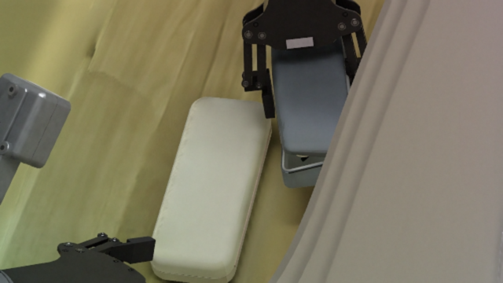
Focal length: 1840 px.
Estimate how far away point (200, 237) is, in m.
1.40
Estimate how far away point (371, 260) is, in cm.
56.0
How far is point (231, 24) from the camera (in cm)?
157.0
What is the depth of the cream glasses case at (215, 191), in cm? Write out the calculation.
Physical size ≈ 6.8 cm
Endpoints: (169, 179), (253, 201)
Apparent size = √((253 − 169)² + (201 − 179)²) = 87 px
Depth = focal length × physical size ÷ apparent size = 1840 × 6.8 ÷ 87 = 143.8 cm
